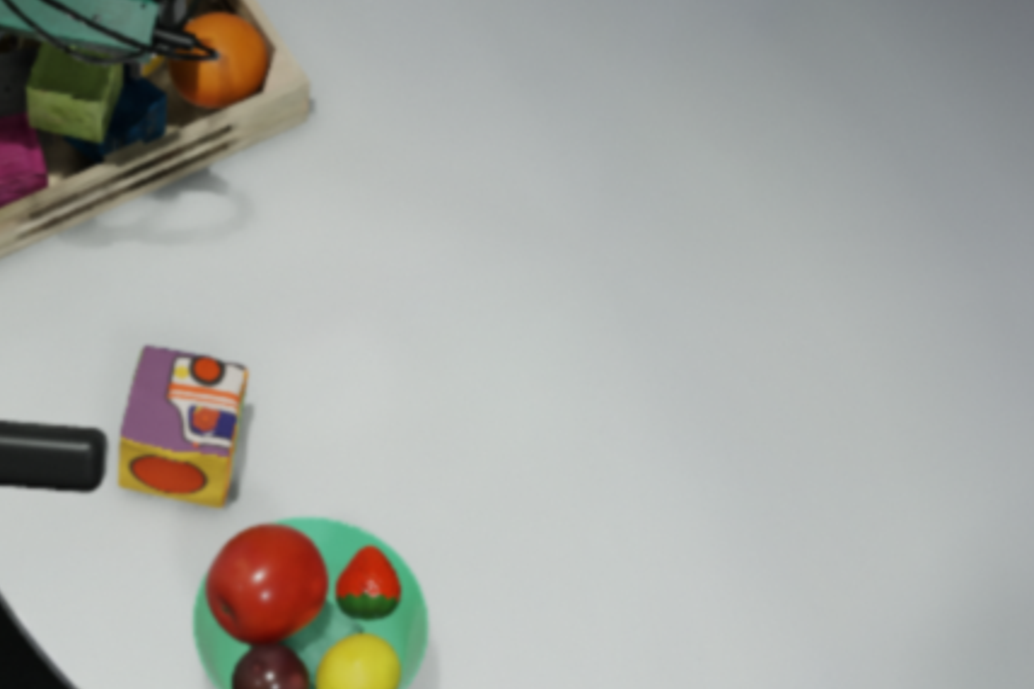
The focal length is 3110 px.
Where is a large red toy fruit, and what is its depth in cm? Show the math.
Location: (254, 610)
Opposite edges: (215, 617), (318, 548)
Span in pixels = sqrt((318 - 215)^2 + (617 - 548)^2) = 124 px
Physical span: about 8.0 cm
Distance = focal length * physical span / span in pixels = 3110 * 8.0 / 124 = 200.6 cm
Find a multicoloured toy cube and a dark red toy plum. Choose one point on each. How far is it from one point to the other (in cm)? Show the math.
Multicoloured toy cube: at (165, 448), depth: about 207.6 cm
Dark red toy plum: at (271, 682), depth: about 198.0 cm
Offset in the image plane: about 16.4 cm
Depth offset = 207.6 - 198.0 = 9.6 cm
Total distance = sqrt(offset in the image plane^2 + depth offset^2) = sqrt(16.4^2 + 9.6^2) = 19.0 cm
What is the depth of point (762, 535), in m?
2.181
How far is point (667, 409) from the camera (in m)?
2.224
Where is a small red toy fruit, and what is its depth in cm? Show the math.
Location: (373, 600)
Opposite edges: (368, 546), (368, 621)
Span in pixels = 621 - 546 = 75 px
Physical span: about 4.9 cm
Distance = focal length * physical span / span in pixels = 3110 * 4.9 / 75 = 203.2 cm
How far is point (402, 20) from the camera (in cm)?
237.0
